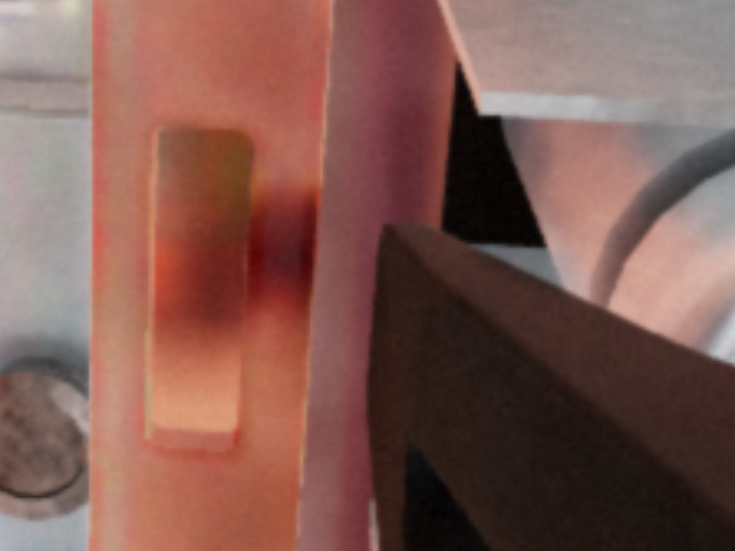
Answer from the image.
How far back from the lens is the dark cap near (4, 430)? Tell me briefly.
About 19.8 cm from the camera.

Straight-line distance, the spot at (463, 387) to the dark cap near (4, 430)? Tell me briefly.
Best guess: 14.6 cm.

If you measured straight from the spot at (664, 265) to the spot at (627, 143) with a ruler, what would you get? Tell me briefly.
About 2.3 cm apart.

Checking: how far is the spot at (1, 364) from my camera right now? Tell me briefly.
The camera is 20.3 cm from the spot at (1, 364).

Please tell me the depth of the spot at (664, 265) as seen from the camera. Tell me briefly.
Around 10.5 cm.

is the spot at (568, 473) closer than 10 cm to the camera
yes

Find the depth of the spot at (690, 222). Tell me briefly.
Estimated at 10.6 cm.

